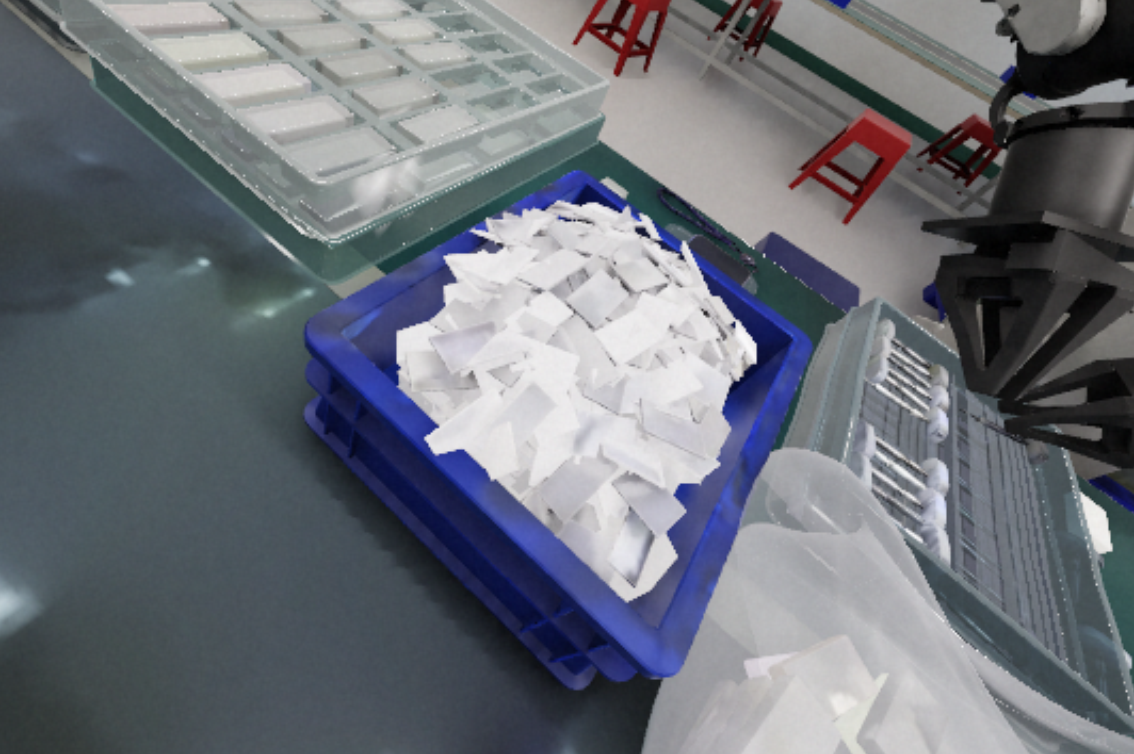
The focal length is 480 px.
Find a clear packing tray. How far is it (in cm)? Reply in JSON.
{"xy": [519, 77], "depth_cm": 58.2}
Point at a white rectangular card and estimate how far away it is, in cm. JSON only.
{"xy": [634, 525], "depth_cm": 23.5}
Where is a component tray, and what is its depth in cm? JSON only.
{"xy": [802, 420], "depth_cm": 42.3}
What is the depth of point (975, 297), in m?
0.310
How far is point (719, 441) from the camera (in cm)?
26.4
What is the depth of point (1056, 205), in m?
0.271
